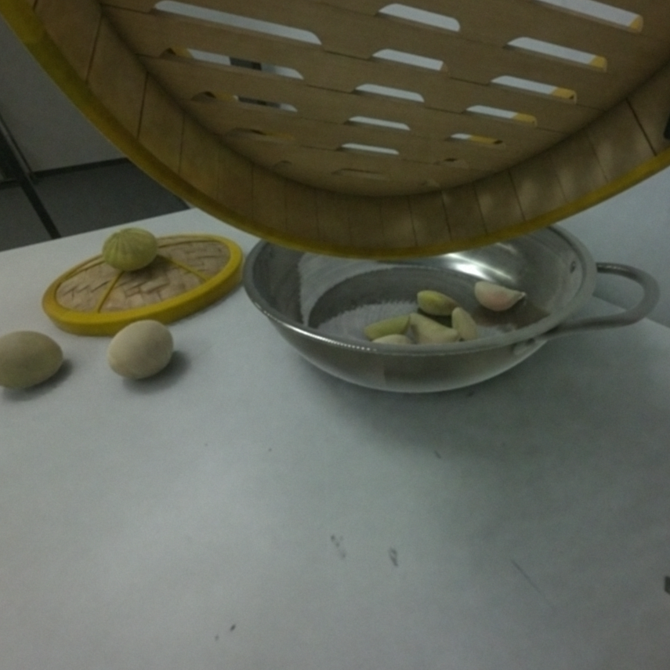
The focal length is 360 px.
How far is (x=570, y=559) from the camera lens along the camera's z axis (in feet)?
0.57

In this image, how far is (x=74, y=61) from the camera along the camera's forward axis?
0.318 feet

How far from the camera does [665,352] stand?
0.896ft

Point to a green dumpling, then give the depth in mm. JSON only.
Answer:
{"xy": [436, 303], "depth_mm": 328}

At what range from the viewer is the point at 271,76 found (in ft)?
0.44

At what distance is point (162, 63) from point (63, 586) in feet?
0.80

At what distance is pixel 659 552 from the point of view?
17.0cm

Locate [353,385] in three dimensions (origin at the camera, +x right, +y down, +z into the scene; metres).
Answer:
(0.015, 0.039, 0.281)

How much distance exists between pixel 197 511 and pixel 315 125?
21.3cm

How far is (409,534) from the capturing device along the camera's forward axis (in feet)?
0.63

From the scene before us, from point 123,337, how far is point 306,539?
20.7 centimetres

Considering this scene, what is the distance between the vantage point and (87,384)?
31.5 cm

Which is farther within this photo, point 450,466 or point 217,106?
point 450,466

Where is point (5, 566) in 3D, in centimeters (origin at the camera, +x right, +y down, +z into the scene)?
(-17.3, 12.2, 20.4)

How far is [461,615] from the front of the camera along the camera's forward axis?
16.2cm

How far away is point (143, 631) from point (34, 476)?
138 millimetres

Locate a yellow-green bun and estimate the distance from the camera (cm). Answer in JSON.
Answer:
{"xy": [137, 247], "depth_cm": 38.0}

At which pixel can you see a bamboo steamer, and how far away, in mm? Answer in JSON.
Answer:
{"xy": [191, 141], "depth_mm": 142}

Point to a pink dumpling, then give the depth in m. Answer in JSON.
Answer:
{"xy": [501, 296], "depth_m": 0.324}

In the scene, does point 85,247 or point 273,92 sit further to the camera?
point 85,247

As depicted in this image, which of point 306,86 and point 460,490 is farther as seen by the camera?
point 460,490
